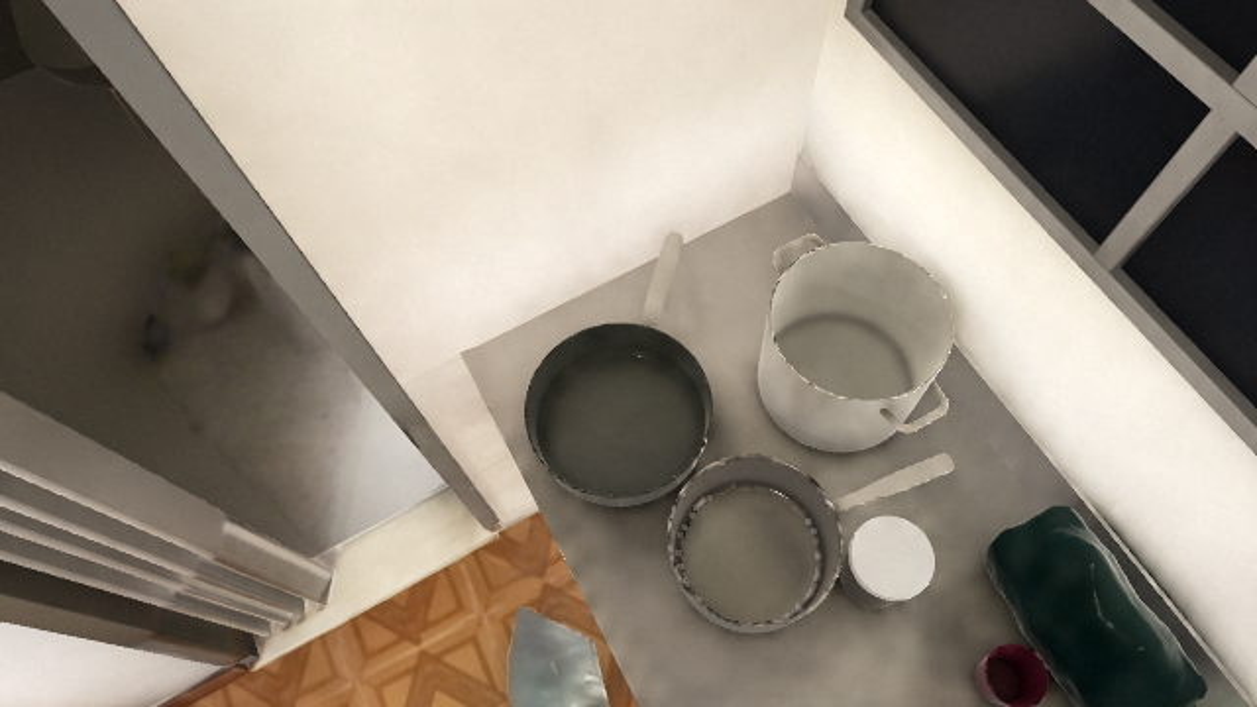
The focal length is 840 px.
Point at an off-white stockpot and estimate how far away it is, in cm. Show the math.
Pixel: (855, 303)
Edge pixels: (844, 451), (872, 243)
Size in the image = sqrt((872 - 844)^2 + (451 - 243)^2) = 210 px
Physical size ≈ 27.2 cm
Depth = focal length * physical size / size in the image = 840 * 27.2 / 210 = 108.8 cm
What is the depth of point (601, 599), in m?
1.075
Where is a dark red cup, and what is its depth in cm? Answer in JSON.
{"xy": [1026, 688], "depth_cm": 99.1}
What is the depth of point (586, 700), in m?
1.735
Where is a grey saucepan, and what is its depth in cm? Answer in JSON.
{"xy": [759, 537], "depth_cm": 109.8}
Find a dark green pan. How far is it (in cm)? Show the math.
Pixel: (613, 444)
Edge pixels: (589, 328), (704, 443)
Size in the image = sqrt((704 - 589)^2 + (443 - 328)^2) = 163 px
Physical size ≈ 22.5 cm
Depth = focal length * physical size / size in the image = 840 * 22.5 / 163 = 116.0 cm
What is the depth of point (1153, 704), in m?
0.914
